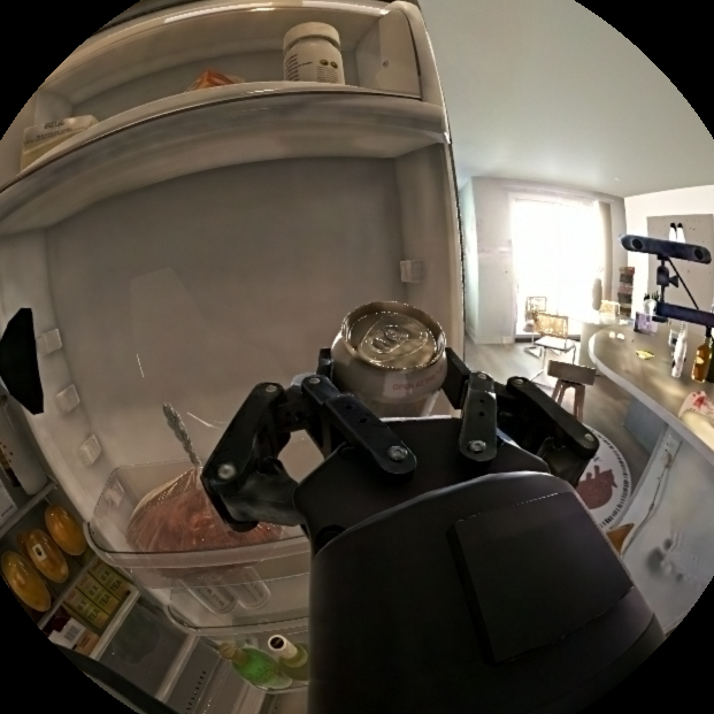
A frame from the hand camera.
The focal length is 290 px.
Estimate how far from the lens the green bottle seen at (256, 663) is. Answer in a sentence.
The depth at the green bottle seen at (256, 663) is 248 mm.
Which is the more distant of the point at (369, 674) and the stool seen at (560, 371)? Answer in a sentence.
Seen from the camera, of the point at (369, 674) and the stool seen at (560, 371) the further one is the stool seen at (560, 371).
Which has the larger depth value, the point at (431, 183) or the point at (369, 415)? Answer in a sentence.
Given the point at (431, 183) and the point at (369, 415), the farther one from the lens is the point at (431, 183).
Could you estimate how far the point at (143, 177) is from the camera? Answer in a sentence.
Relative to the camera, the point at (143, 177) sits at a depth of 158 mm.
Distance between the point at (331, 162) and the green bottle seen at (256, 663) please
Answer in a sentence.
The 3D distance between the point at (331, 162) and the green bottle seen at (256, 663) comes to 685 mm.
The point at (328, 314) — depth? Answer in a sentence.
Looking through the camera, the point at (328, 314) is about 271 mm away.
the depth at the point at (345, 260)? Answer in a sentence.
The z-distance from the camera to the point at (345, 260) is 261 mm.
